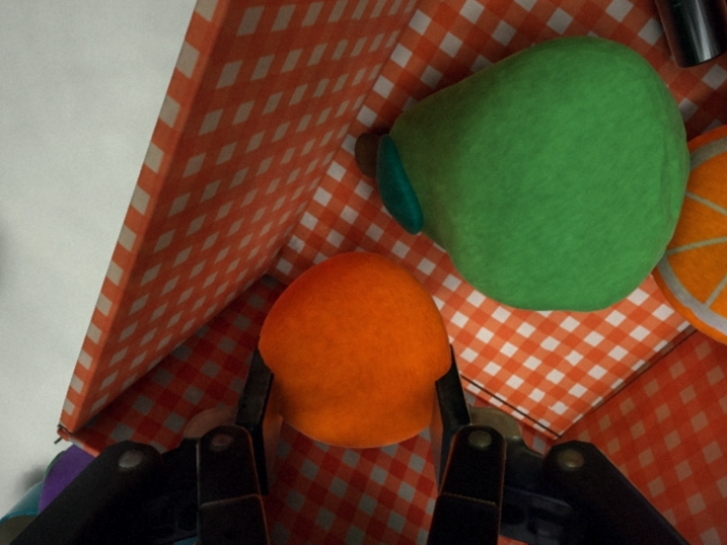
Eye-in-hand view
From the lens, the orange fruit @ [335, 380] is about 15.4 cm away.
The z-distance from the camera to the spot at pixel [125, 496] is 12.3 cm.
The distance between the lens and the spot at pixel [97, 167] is 24.8 cm.
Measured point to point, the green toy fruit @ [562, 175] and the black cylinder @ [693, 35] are 5.8 cm apart.
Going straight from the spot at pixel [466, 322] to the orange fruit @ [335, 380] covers 8.0 cm.
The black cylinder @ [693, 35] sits 15.1 cm from the camera.
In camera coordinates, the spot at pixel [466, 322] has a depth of 22.1 cm.
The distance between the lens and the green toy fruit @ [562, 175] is 12.9 cm.
